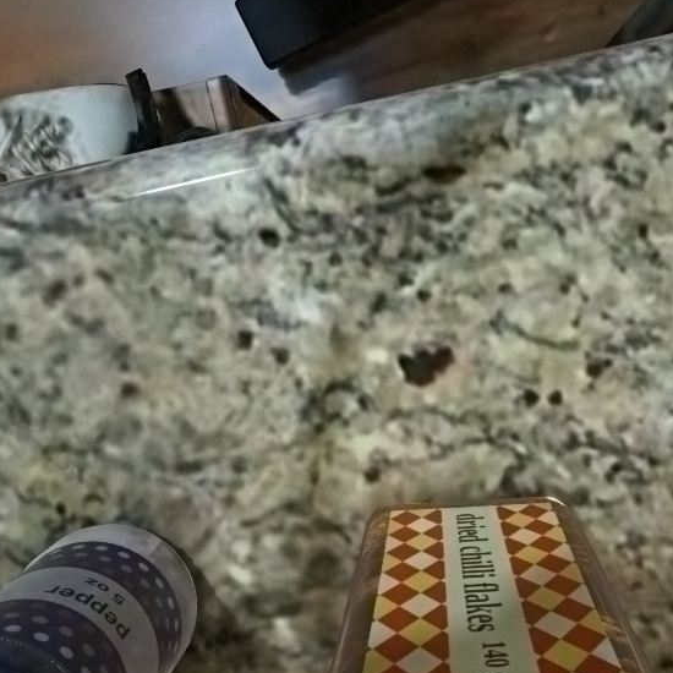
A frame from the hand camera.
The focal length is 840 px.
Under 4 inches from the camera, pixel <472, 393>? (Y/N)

N

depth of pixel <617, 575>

8.9 inches, roughly.

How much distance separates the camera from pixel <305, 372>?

I'd say 9.1 inches.

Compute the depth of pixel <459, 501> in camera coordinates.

It's about 9.0 inches away.

